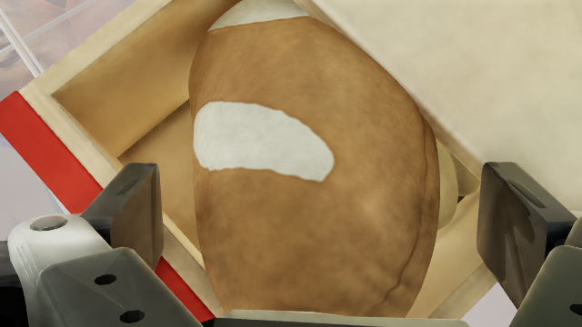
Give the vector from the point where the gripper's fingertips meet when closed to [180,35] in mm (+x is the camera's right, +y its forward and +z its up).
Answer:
(-39, 30, 44)

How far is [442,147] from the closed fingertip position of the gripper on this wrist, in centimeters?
8.6

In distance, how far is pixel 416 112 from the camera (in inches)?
5.60

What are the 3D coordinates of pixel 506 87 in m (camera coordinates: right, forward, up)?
(0.051, 0.146, 0.018)

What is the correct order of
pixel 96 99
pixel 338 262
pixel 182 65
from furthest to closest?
pixel 182 65, pixel 96 99, pixel 338 262

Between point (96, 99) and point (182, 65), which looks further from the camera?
point (182, 65)

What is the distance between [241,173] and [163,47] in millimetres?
64

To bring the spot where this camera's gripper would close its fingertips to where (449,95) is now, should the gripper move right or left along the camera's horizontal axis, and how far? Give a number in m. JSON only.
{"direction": "right", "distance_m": 0.031}

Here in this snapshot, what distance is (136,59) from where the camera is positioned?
0.554 ft

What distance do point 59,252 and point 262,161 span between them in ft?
0.17

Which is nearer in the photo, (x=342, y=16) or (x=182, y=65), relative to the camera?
(x=342, y=16)

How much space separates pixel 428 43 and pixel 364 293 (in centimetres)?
6.3

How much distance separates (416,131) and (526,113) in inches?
1.15

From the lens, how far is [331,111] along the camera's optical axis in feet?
0.43

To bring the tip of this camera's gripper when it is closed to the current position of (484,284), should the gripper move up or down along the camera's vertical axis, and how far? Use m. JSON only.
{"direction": "down", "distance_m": 0.023}

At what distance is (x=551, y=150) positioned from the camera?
0.14m

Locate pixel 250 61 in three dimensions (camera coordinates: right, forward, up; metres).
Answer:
(-0.010, 0.149, 0.025)

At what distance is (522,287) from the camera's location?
0.373ft

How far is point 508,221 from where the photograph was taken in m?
0.12

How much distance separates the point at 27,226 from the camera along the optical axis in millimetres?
93

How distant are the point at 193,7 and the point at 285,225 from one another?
0.254ft

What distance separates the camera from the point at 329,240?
0.390 ft

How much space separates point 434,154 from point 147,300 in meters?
0.09

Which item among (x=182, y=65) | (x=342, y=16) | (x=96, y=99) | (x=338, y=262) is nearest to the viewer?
(x=338, y=262)

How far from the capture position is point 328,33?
0.479ft

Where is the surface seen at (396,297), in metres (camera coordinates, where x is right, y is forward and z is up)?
(0.022, 0.124, -0.027)

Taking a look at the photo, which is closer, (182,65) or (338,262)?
(338,262)
